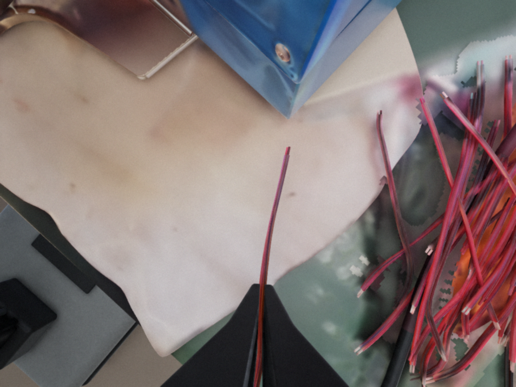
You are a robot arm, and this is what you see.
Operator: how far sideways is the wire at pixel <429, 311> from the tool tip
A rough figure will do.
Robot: right by 9 cm
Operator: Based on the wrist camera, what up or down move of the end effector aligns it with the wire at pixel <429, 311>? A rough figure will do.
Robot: down by 3 cm
